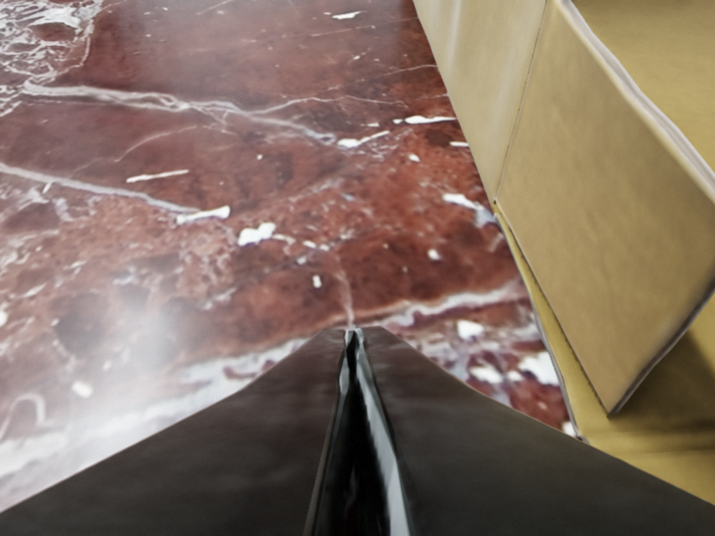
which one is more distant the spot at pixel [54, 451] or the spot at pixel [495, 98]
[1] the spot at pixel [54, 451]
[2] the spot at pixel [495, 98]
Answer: 2
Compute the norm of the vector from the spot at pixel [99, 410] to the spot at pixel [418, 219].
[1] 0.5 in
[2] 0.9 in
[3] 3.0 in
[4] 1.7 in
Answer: 3
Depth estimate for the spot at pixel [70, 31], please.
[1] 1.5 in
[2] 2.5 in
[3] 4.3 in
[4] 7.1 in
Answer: 4
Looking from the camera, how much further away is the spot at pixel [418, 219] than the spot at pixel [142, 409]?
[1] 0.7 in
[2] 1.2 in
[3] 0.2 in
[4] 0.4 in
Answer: 2
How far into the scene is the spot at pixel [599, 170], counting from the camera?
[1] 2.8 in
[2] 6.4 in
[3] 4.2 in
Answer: 1
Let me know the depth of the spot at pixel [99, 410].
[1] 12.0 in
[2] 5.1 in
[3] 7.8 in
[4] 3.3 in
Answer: 4
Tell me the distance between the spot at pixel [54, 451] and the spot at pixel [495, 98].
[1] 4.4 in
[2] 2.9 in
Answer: 1
